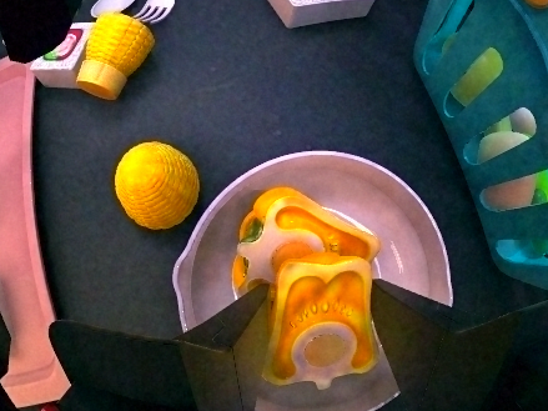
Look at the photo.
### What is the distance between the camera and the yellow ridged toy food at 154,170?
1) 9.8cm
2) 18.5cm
1

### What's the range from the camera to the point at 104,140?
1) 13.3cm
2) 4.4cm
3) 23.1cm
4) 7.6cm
1

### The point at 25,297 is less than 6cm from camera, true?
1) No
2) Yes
1

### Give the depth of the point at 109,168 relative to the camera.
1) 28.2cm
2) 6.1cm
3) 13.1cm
3

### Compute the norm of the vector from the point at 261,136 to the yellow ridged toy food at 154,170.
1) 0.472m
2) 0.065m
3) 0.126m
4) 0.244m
2

